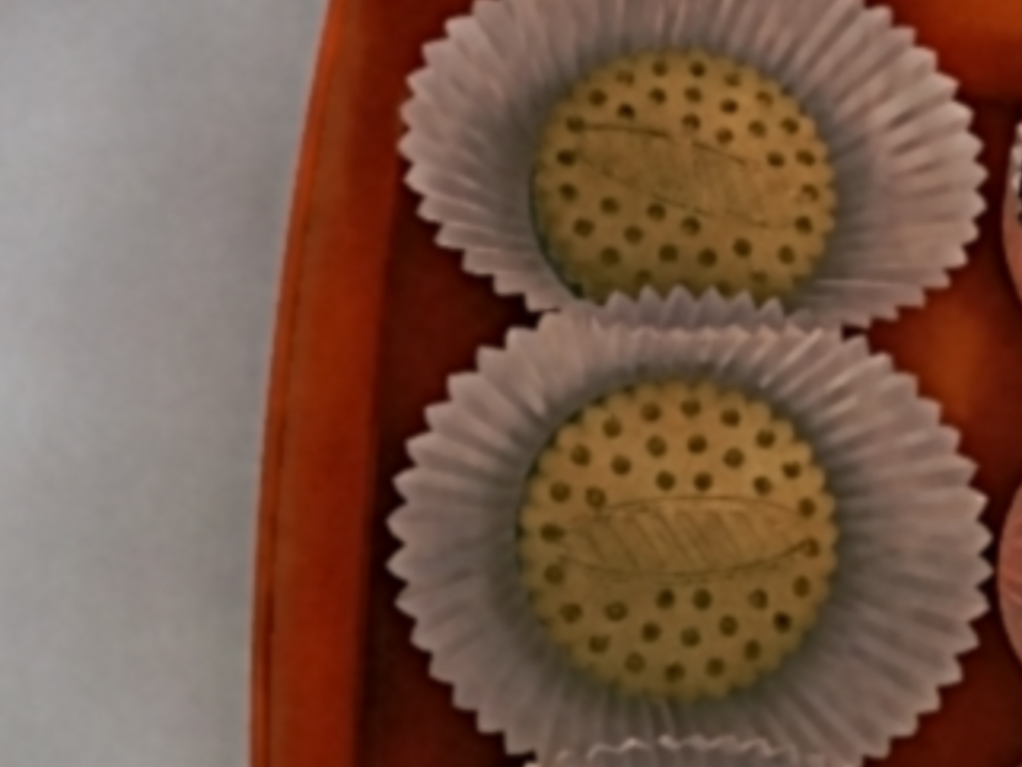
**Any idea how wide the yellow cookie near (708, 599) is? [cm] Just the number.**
4.8

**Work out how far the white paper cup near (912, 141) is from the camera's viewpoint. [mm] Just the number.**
114

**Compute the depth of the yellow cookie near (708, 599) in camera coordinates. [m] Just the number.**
0.122

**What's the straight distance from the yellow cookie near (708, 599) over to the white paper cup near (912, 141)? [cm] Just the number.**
7.9

